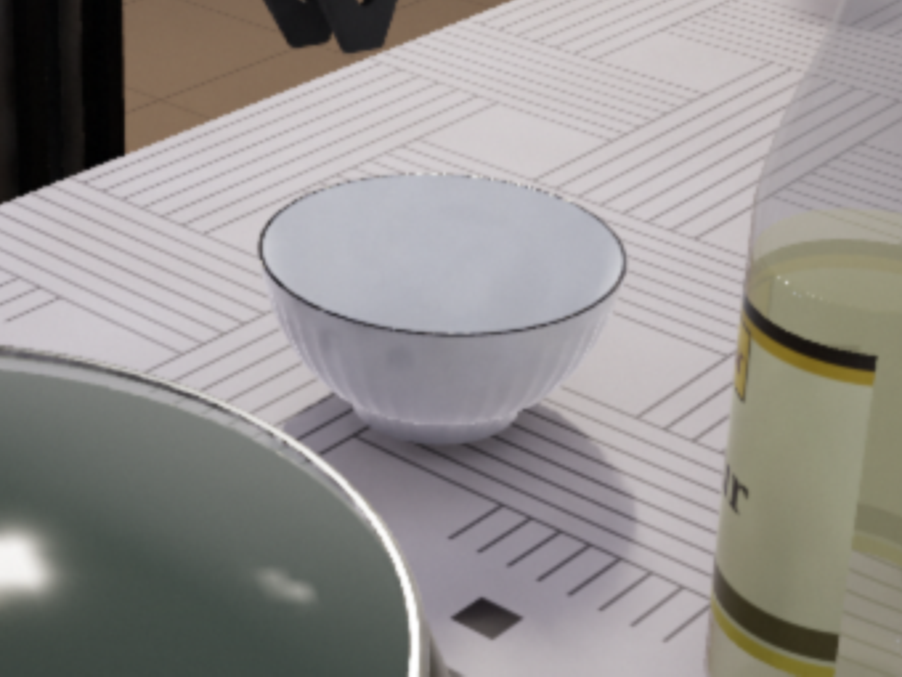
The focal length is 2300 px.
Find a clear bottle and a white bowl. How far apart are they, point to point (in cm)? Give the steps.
Clear bottle: at (823, 497), depth ≈ 55.1 cm
White bowl: at (452, 319), depth ≈ 76.9 cm
Gap in the image plane ≈ 8.8 cm
Depth gap = 76.9 − 55.1 = 21.8 cm
Distance = √(gap in the image plane² + depth gap²) = √(8.8² + 21.8²) = 23.5 cm
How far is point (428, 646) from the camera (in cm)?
45.9
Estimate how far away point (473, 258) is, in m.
0.776
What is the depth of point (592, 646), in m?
0.631
